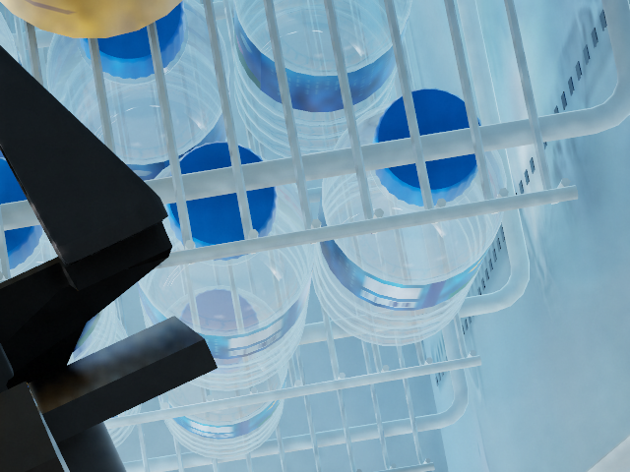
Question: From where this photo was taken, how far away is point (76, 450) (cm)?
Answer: roughly 40.8 cm

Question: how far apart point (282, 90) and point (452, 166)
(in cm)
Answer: roughly 7.1 cm

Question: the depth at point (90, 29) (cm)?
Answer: roughly 53.5 cm

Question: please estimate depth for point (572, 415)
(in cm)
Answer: roughly 78.1 cm

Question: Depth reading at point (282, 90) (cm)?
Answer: roughly 54.9 cm

